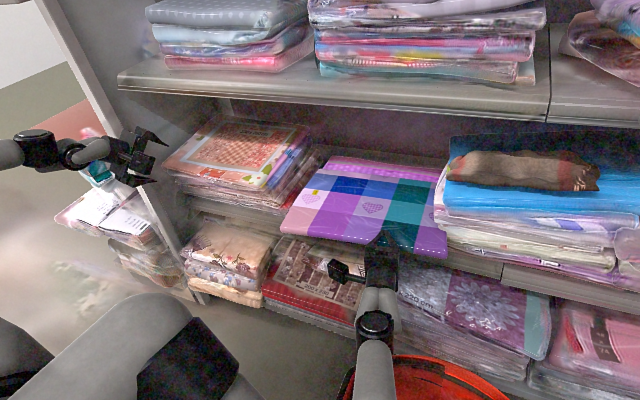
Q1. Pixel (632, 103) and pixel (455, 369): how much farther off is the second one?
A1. 23.7 cm.

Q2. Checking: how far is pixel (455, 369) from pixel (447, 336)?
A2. 17.4 cm.

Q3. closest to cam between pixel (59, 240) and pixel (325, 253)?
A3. Pixel (325, 253).

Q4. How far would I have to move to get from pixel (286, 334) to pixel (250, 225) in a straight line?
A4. 37.8 cm.

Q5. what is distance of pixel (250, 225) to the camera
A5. 121.2 cm.

